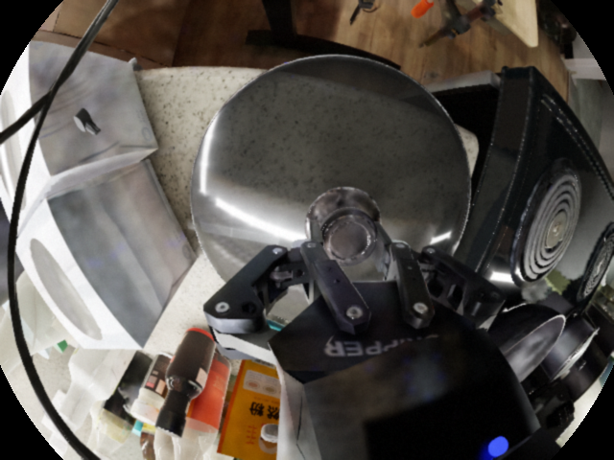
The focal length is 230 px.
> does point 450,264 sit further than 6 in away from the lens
no
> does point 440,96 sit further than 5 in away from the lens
yes
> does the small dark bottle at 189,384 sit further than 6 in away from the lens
yes
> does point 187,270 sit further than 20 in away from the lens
no
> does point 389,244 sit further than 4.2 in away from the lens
yes
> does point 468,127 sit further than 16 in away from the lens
no
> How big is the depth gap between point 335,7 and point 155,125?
21.1 in
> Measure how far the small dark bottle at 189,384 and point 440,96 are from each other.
20.6 in
